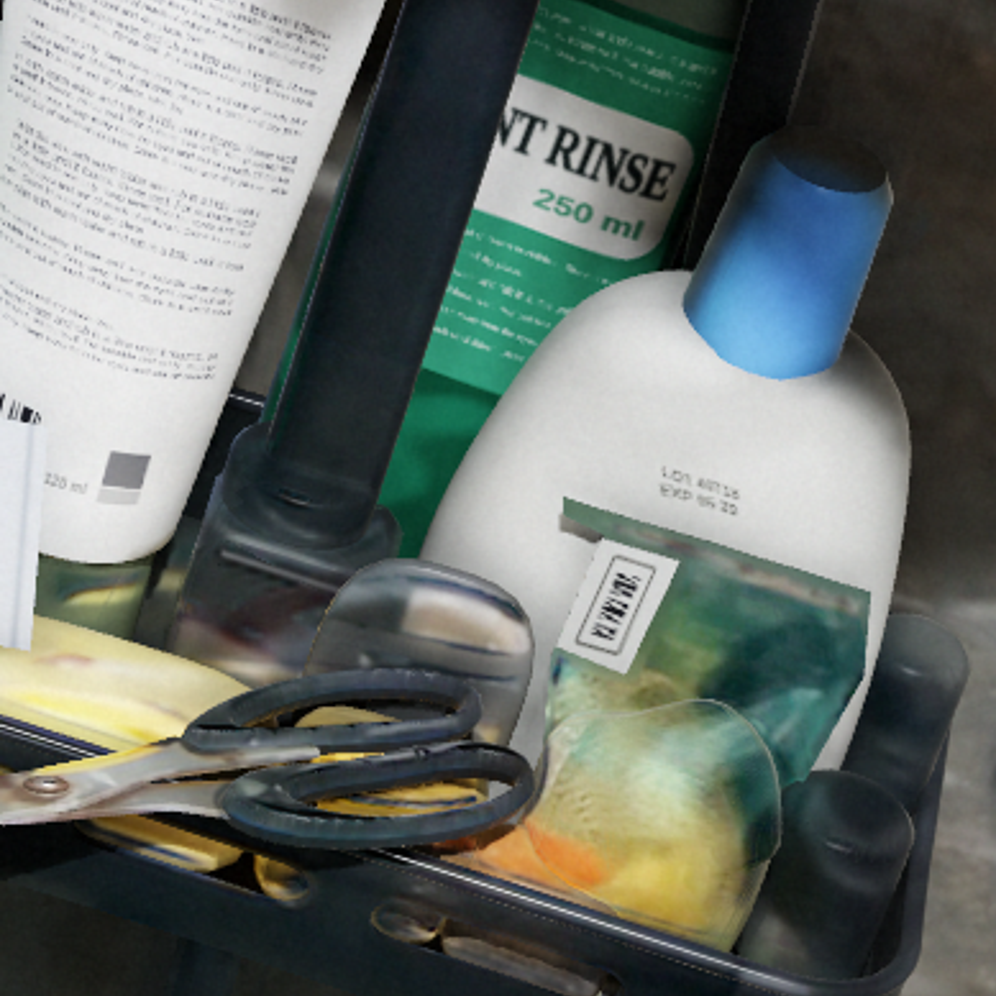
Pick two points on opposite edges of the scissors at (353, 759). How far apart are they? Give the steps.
True size ≈ 8.8 cm
Opposite edges: (85, 759), (526, 759)
Size in the image = 526 - 85 = 441 px
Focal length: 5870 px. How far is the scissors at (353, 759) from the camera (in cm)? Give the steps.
Depth = focal length × true size / size in the image = 5870 × 8.8 / 441 = 117.1 cm
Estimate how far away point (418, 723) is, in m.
1.182
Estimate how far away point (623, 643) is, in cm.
119.8
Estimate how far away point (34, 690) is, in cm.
117.5
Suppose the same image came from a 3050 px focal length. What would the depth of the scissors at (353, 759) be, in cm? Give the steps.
Depth = focal length × true size / size in the image = 3050 × 8.8 / 441 = 60.9 cm
